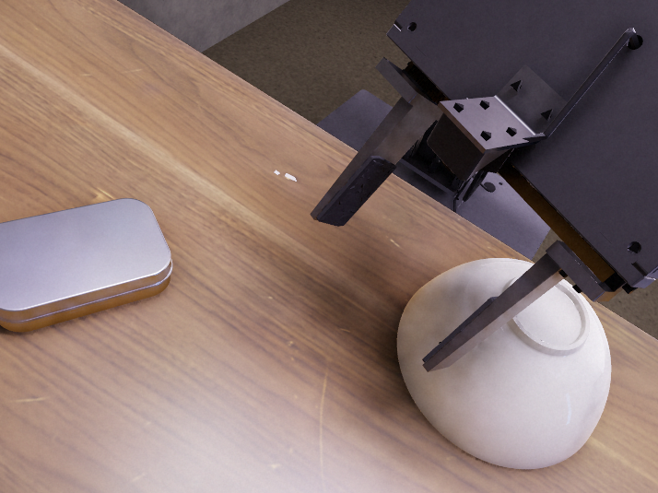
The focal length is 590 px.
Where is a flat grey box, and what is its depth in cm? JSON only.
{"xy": [103, 252], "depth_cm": 33.4}
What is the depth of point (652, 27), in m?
0.215
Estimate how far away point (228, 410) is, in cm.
32.3
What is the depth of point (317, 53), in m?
2.006
